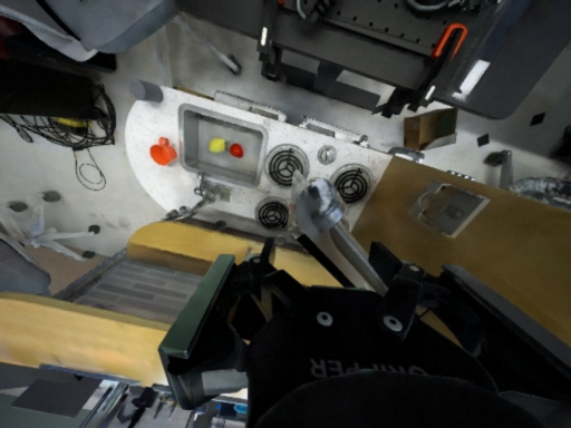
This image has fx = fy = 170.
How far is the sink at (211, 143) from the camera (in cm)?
48.7
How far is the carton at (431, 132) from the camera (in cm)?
78.6
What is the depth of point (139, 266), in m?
0.379
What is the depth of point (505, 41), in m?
0.254
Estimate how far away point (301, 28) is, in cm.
26.4
